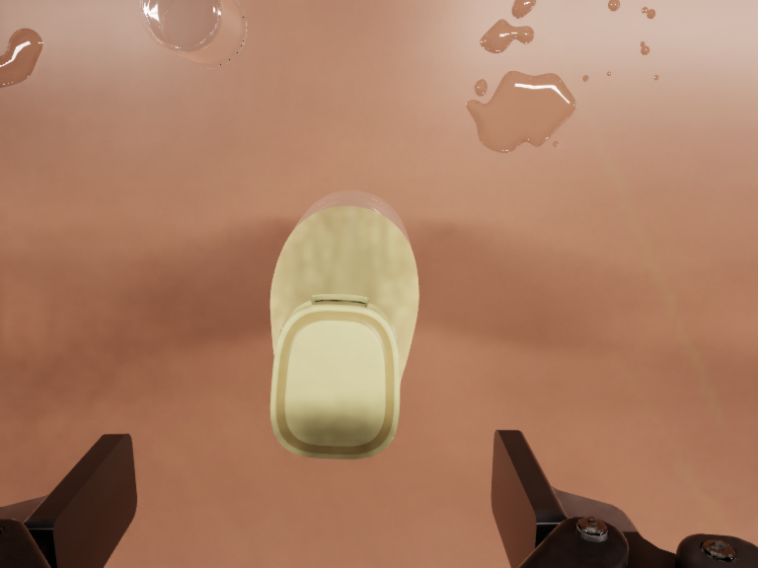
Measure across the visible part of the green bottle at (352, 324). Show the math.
Actual size: about 5.5 cm
Edge pixels: (271, 324), (415, 324)
Apparent size = 415 - 271 = 144 px
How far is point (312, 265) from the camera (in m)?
0.23
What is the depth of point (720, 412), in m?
0.45
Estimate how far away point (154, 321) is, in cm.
42.4
